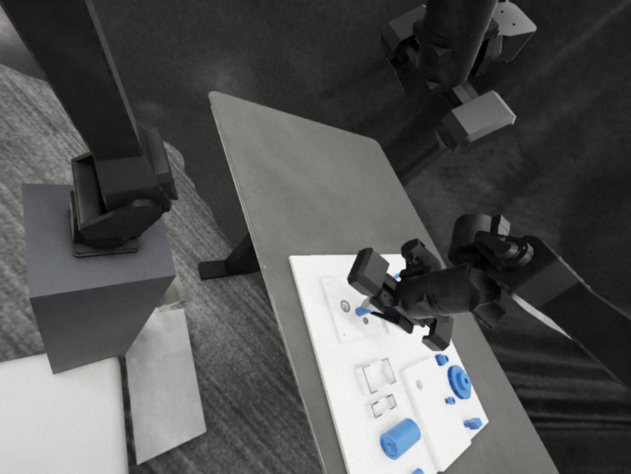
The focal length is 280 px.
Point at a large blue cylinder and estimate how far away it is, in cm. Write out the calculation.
Position in the image: (394, 438)
Opposite edges: (383, 451), (417, 424)
Apparent span = √((417 − 383)² + (451 − 424)²) = 43 px
Physical span ≈ 6.6 cm
Distance = focal length × physical span ÷ apparent span = 280 × 6.6 ÷ 43 = 43.0 cm
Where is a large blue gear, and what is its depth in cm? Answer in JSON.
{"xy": [456, 377], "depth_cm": 58.2}
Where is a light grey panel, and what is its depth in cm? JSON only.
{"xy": [166, 413], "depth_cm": 85.1}
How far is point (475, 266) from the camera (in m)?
0.33
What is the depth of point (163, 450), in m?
0.81
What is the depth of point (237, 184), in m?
0.52
